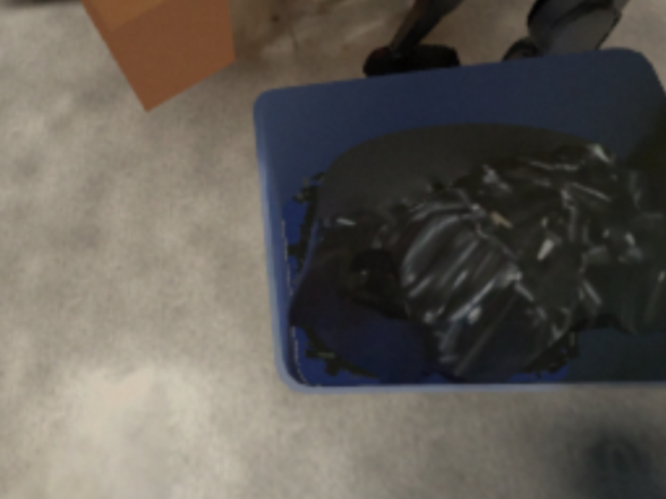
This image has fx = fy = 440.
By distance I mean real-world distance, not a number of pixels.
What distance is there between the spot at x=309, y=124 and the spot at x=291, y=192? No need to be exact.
The segment joining the spot at x=309, y=124 and the spot at x=291, y=192 has a length of 20 cm.
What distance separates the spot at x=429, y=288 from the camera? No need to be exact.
The z-distance from the camera to the spot at x=429, y=288 is 70 cm.
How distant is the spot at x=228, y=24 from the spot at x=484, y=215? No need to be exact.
Straight-line distance, the spot at x=484, y=215 to the spot at x=228, y=24: 79 cm.
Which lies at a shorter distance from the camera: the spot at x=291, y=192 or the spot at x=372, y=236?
Out of the spot at x=291, y=192 and the spot at x=372, y=236, closest to the camera is the spot at x=372, y=236.
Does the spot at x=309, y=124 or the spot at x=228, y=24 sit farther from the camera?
Of the spot at x=309, y=124 and the spot at x=228, y=24, the more distant from the viewpoint is the spot at x=228, y=24.
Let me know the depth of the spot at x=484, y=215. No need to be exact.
The distance between the lens and the spot at x=484, y=215 is 68 cm.
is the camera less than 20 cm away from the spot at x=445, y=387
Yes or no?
no
